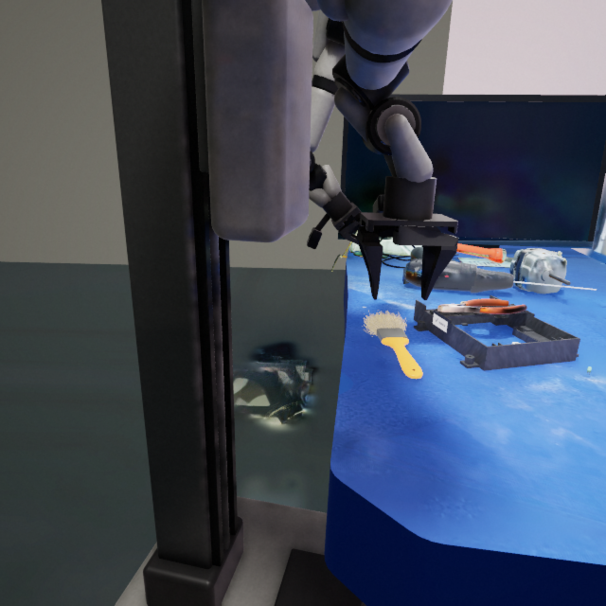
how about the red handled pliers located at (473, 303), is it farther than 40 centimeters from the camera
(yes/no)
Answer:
yes
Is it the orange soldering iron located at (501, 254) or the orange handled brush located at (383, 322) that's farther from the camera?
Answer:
orange soldering iron
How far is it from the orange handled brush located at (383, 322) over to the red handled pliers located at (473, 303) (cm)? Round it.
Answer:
13
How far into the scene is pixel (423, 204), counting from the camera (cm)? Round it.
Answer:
50
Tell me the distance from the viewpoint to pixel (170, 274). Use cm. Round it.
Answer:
61
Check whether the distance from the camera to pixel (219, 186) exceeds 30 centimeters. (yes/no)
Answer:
yes
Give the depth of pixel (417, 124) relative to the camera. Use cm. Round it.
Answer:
48
